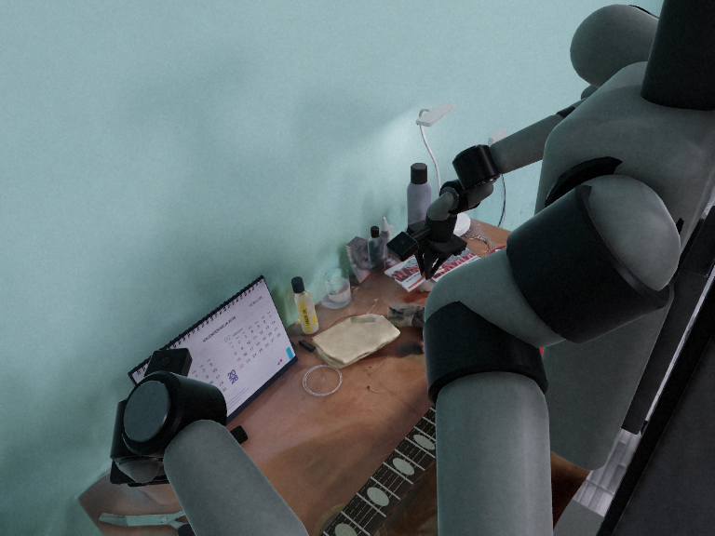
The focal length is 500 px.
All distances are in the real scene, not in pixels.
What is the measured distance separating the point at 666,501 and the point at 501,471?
0.395m

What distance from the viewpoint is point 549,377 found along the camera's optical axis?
534mm

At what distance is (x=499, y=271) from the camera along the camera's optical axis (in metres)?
0.360

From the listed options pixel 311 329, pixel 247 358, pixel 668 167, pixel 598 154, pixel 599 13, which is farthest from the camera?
pixel 311 329

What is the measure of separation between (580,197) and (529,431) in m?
0.153

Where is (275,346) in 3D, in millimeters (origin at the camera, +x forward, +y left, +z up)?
(876, 144, -137)

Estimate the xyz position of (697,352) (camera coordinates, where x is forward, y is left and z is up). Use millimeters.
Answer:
(457, -309, -77)

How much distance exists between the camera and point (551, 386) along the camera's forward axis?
0.539 meters

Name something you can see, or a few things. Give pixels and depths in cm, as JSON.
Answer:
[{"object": "clear cup", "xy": [332, 280], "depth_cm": 105.9}, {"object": "black-capped bottle", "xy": [378, 262], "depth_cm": 109.1}, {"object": "beige cloth", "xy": [338, 352], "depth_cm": 92.0}, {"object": "scissors", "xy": [157, 520], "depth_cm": 70.2}, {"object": "red electric guitar", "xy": [357, 511], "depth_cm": 60.5}]

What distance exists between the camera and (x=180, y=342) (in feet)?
2.426

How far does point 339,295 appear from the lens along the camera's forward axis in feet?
3.374

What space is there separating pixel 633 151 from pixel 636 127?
2.0cm

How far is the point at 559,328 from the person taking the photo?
332mm

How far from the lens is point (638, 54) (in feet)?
1.671

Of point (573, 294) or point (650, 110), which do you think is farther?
point (650, 110)

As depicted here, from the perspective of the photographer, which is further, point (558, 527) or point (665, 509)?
point (558, 527)

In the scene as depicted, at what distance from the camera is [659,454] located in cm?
53.7

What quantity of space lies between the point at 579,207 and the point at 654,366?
24.8cm
